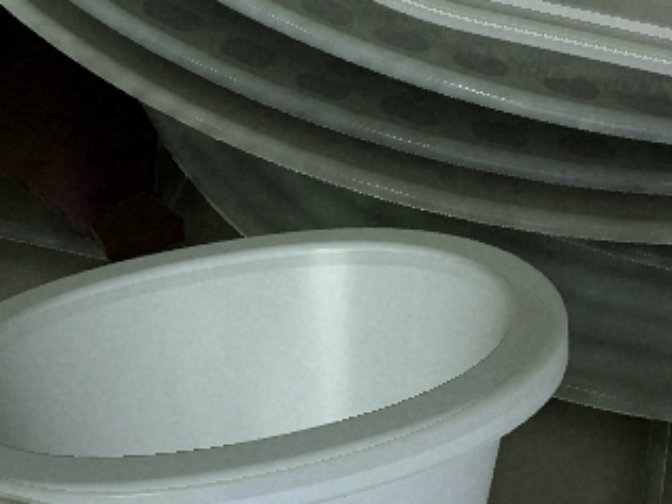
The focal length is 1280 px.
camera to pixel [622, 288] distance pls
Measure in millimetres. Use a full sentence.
The depth at pixel [622, 288] is 225 millimeters.

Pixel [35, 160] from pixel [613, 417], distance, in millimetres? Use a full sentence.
The real-world distance between pixel [35, 160] and pixel [613, 417] is approximately 125 millimeters.

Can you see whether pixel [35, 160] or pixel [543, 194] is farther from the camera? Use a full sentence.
Comparing pixel [543, 194] and pixel [35, 160], the more distant object is pixel [35, 160].

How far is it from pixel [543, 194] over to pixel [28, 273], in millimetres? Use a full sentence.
Pixel [543, 194] and pixel [28, 273] sit about 117 millimeters from each other.

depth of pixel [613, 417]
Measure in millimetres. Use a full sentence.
The camera is separated from pixel [613, 417] by 236 millimeters.

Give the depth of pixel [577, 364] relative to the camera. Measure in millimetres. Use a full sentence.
The estimated depth of pixel [577, 364] from the camera is 223 millimeters.

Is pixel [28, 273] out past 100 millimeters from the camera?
Yep.

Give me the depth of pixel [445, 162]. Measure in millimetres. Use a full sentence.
Seen from the camera, pixel [445, 162] lies at a depth of 186 millimeters.

